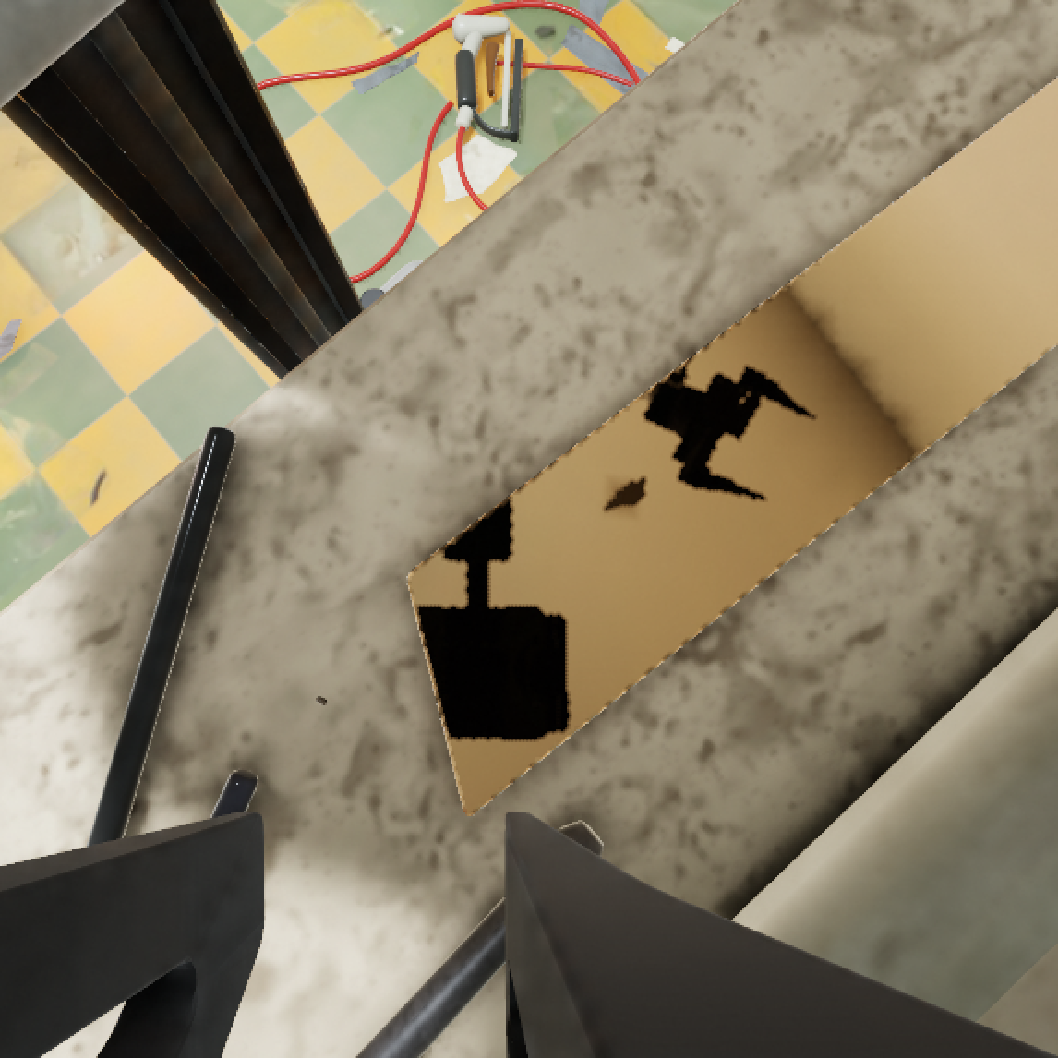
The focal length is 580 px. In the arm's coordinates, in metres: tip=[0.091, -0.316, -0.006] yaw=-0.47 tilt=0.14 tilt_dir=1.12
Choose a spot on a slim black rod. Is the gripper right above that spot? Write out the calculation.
Slim black rod: pixel (453, 983)
Spot straight below the gripper: (449, 711)
Error right in the image ≈ 0.001 m
Error up in the image ≈ -0.062 m
Image right, in the arm's axes = (cos(yaw), sin(yaw)) = (cos(-0.47), sin(-0.47)) = (0.892, -0.453)
Image up, in the arm's axes = (-sin(yaw), cos(yaw)) = (0.453, 0.892)
Move = error right × image right + error up × image up = 0.001 × (0.892, -0.453) + (-0.062) × (0.453, 0.892) = (-0.027, -0.056) m
Target = tip + move = (0.091, -0.316) + (-0.027, -0.056) = (0.064, -0.372) m
Length of the move = √((-0.027)² + (-0.056)²) = 0.062 m
Lined up (within 0.02 m)? 0.062 ≥ 0.02, so no
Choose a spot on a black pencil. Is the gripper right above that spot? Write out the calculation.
Black pencil: pixel (126, 791)
Spot straight below the gripper: (449, 711)
Error right in the image ≈ -0.082 m
Error up in the image ≈ -0.019 m
Image right, in the arm's axes = (cos(yaw), sin(yaw)) = (cos(-0.47), sin(-0.47)) = (0.892, -0.453)
Image up, in the arm's axes = (-sin(yaw), cos(yaw)) = (0.453, 0.892)
Move = error right × image right + error up × image up = -0.082 × (0.892, -0.453) + (-0.019) × (0.453, 0.892) = (-0.082, 0.020) m
Target = tip + move = (0.091, -0.316) + (-0.082, 0.020) = (0.009, -0.296) m
Length of the move = √((-0.082)² + 0.020²) = 0.084 m
Lined up (within 0.02 m)? 0.084 ≥ 0.02, so no
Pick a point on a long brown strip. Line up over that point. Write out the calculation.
Long brown strip: pixel (1014, 252)
Spot straight below the gripper: (449, 711)
Error right in the image ≈ 0.158 m
Error up in the image ≈ 0.125 m
Image right, in the arm's axes = (cos(yaw), sin(yaw)) = (cos(-0.47), sin(-0.47)) = (0.892, -0.453)
Image up, in the arm's axes = (-sin(yaw), cos(yaw)) = (0.453, 0.892)
Move = error right × image right + error up × image up = 0.158 × (0.892, -0.453) + 0.125 × (0.453, 0.892) = (0.198, 0.040) m
Target = tip + move = (0.091, -0.316) + (0.198, 0.040) = (0.289, -0.276) m
Length of the move = √(0.198² + 0.040²) = 0.202 m
Lined up before the move (within 0.02 m)? 0.202 ≥ 0.02, so no
